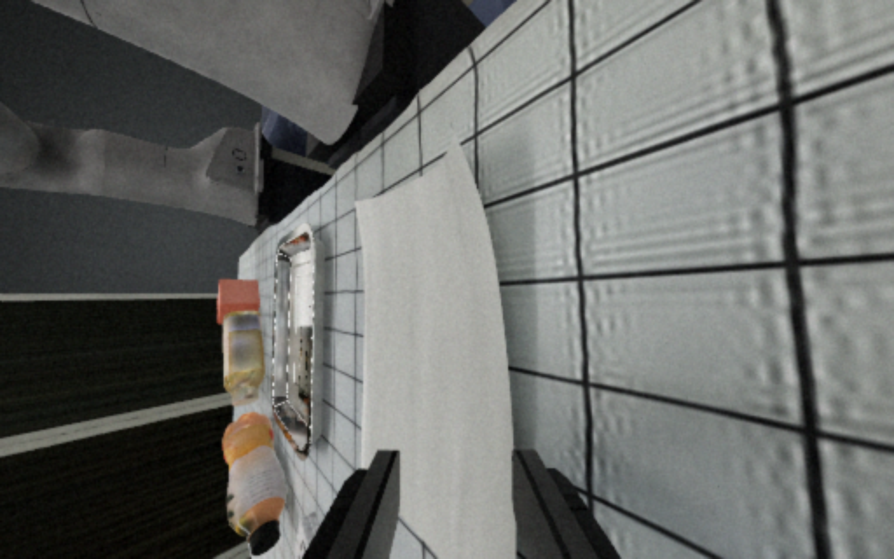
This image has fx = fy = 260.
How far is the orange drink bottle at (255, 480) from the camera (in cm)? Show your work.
Physical size: about 17.1 cm
Opposite edges: (251, 412), (259, 527)
Size in the image = sqrt((259 - 251)^2 + (527 - 412)^2) = 115 px
Distance = focal length * physical size / size in the image = 260 * 17.1 / 115 = 38.7 cm
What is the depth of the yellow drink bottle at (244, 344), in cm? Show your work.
Physical size: about 15.2 cm
Opposite edges: (244, 310), (244, 387)
Size in the image = 387 - 310 = 77 px
Distance = focal length * physical size / size in the image = 260 * 15.2 / 77 = 51.3 cm
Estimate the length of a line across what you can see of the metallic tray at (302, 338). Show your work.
Physical size: about 25.6 cm
Opposite edges: (295, 454), (299, 225)
Size in the image = sqrt((299 - 295)^2 + (454 - 225)^2) = 229 px
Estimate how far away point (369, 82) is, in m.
0.19
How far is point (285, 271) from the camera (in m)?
0.40
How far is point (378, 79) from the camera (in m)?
0.18
